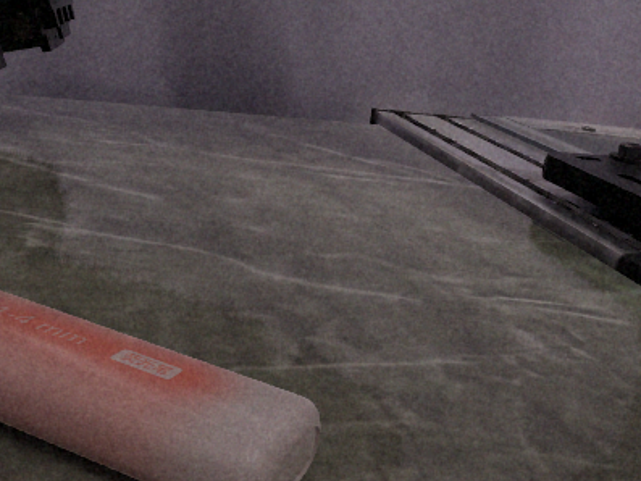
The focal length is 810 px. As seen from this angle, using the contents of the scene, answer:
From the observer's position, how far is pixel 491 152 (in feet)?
1.384

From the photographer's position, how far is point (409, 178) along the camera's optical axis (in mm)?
347

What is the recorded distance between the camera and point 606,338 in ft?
0.655

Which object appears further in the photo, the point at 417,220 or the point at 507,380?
the point at 417,220

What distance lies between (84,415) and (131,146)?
0.237m

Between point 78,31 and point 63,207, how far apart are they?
26.6 cm

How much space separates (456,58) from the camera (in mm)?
540

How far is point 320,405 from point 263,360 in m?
0.020

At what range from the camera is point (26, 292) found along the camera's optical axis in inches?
7.16

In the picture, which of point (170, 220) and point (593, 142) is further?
point (593, 142)

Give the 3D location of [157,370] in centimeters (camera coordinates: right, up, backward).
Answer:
(-2.5, -2.0, -12.3)

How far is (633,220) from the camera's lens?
278 mm

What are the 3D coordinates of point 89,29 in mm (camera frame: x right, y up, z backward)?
(-137, 125, -479)

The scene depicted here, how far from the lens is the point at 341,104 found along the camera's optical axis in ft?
1.745

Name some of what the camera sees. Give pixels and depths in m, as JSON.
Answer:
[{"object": "highlighter", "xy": [147, 402], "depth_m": 0.116}]

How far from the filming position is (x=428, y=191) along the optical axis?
0.328 meters

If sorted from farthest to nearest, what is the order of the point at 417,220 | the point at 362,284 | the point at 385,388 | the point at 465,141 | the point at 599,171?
the point at 465,141 → the point at 599,171 → the point at 417,220 → the point at 362,284 → the point at 385,388
